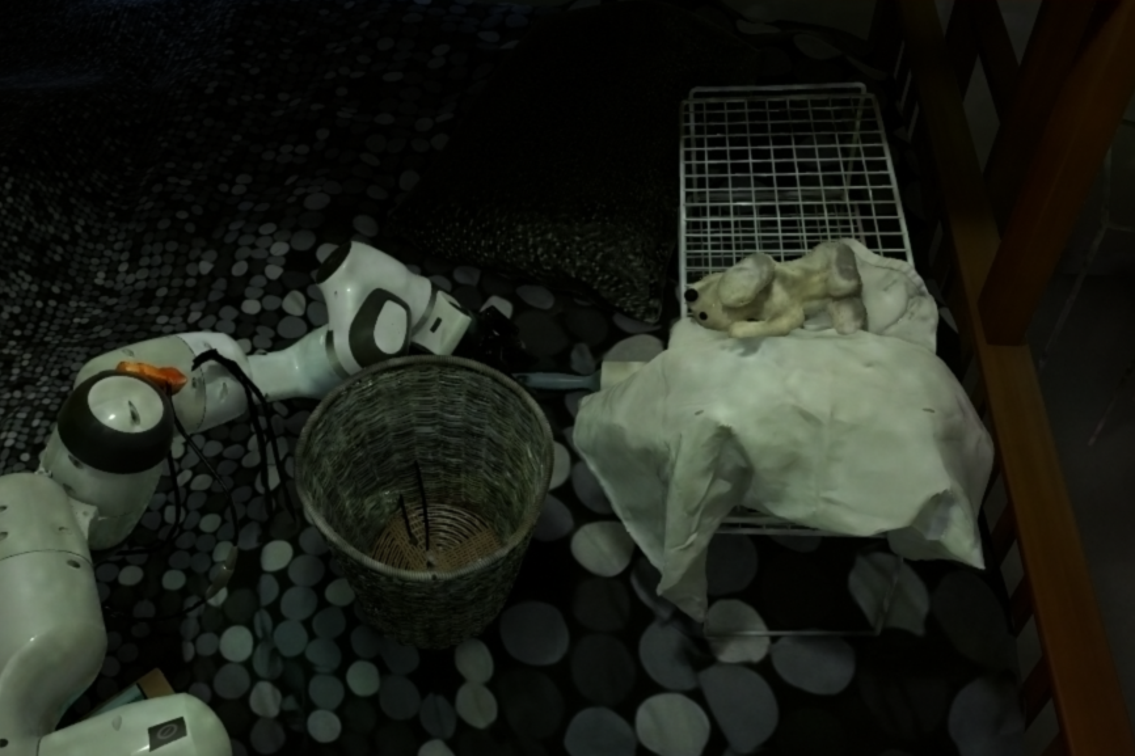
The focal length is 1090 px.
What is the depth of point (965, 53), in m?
1.873
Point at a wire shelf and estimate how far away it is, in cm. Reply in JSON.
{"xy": [885, 147], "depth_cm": 134.3}
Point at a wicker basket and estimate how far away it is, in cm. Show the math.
Location: (446, 599)
Endpoints: (331, 552), (550, 428)
Size in the image = √((550 − 331)² + (552 − 428)²) = 252 px
Physical size ≈ 26.8 cm
Distance from the camera = focal length × physical size / size in the image = 1090 × 26.8 / 252 = 115.9 cm
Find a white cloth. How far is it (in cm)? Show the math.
Location: (787, 444)
Endpoints: (636, 544), (958, 380)
Size in the image = √((958 − 636)² + (544 − 380)²) = 361 px
Physical size ≈ 38.6 cm
Distance from the camera = focal length × physical size / size in the image = 1090 × 38.6 / 361 = 116.5 cm
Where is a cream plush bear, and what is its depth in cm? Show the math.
Location: (781, 300)
Endpoints: (685, 292), (862, 287)
Size in the image = √((862 − 685)² + (292 − 287)²) = 177 px
Physical size ≈ 18.0 cm
Distance from the camera = focal length × physical size / size in the image = 1090 × 18.0 / 177 = 110.8 cm
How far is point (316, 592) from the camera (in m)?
1.368
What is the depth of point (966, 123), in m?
1.710
